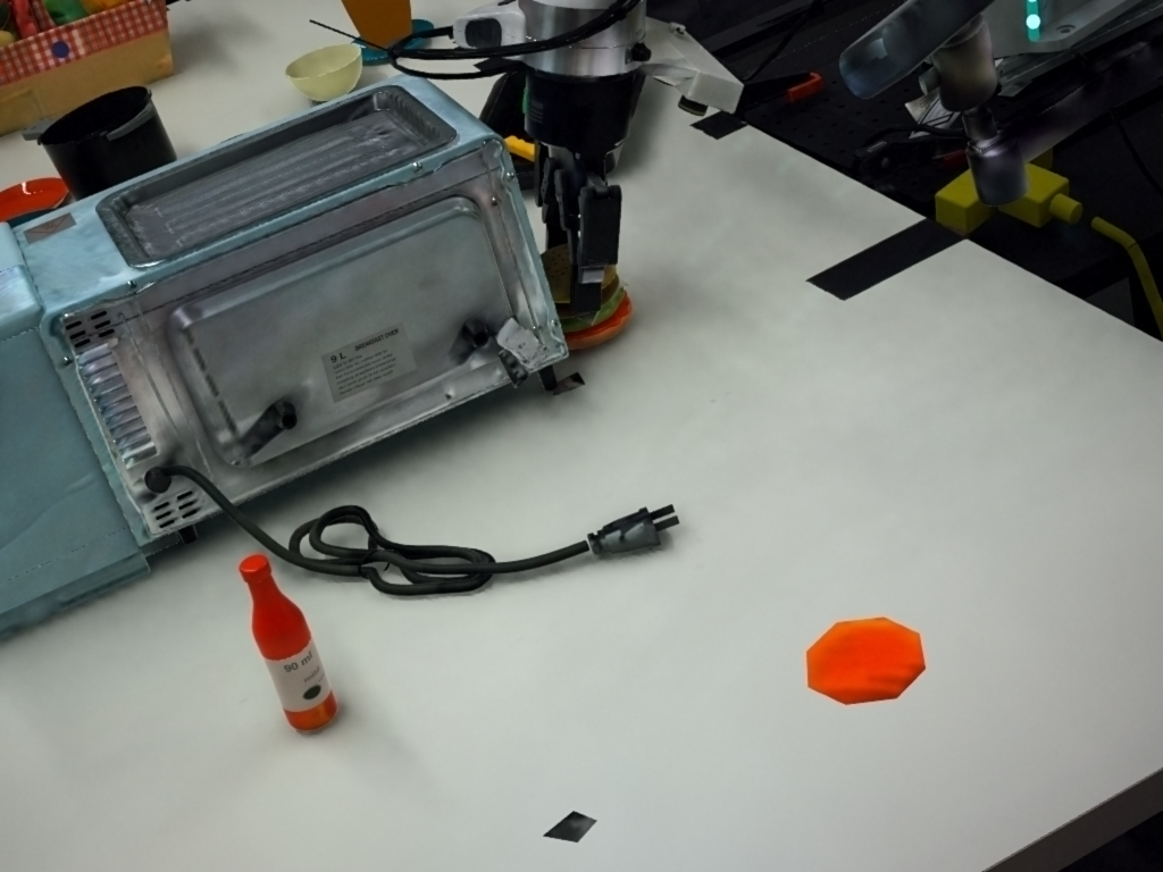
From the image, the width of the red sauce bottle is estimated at 0.03 m.
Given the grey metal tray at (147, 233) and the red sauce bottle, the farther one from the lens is the grey metal tray.
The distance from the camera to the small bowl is 2.00 m.
